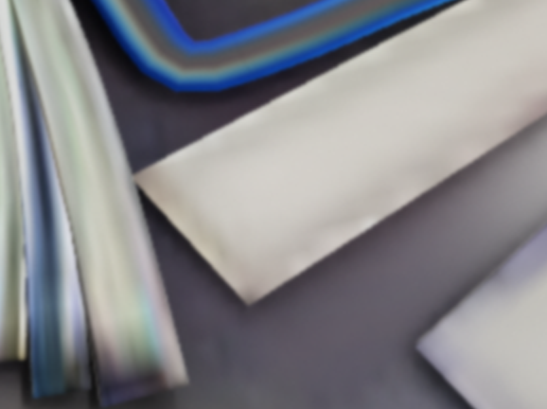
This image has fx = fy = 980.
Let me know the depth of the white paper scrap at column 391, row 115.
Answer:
approximately 20.4 centimeters
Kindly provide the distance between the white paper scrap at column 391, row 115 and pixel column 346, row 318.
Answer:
approximately 4.6 centimeters
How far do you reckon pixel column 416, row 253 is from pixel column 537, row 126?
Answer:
approximately 4.1 centimeters
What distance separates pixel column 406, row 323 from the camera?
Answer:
approximately 18.4 centimeters
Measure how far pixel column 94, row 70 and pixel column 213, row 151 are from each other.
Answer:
approximately 3.0 centimeters
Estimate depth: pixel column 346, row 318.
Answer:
approximately 18.5 centimeters
